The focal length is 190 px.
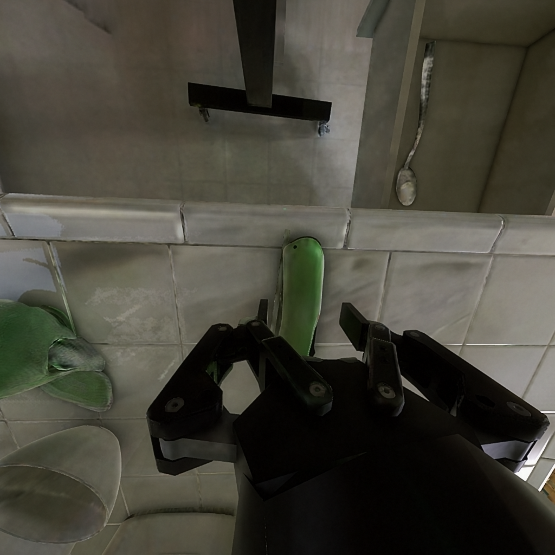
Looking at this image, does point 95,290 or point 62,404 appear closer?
point 95,290

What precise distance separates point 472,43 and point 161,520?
2.835 feet

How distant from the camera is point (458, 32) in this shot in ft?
0.926

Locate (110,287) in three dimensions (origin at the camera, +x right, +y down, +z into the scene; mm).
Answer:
(-171, 10, 194)

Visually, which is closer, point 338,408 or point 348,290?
point 338,408

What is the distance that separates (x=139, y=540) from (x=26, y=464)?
8.39 inches

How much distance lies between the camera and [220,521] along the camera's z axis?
0.283 meters

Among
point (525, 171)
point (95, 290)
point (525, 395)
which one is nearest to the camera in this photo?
point (95, 290)

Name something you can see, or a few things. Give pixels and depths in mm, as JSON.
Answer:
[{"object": "green cloth", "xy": [24, 325], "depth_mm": 173}, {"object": "bowl", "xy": [45, 495], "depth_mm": 225}, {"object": "grey spoon", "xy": [406, 190], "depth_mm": 350}, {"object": "green lighter", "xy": [296, 321], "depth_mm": 190}]

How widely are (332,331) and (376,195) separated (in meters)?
0.205

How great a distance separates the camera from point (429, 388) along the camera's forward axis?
0.102 m

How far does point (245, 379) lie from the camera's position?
0.233 meters

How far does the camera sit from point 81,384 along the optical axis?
0.218 metres

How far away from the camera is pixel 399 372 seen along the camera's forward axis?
79 millimetres

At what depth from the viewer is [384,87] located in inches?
10.35

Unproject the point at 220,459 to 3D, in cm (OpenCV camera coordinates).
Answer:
(-1.9, 6.2, 6.5)

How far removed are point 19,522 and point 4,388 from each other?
0.178 metres

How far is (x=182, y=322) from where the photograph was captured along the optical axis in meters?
0.208
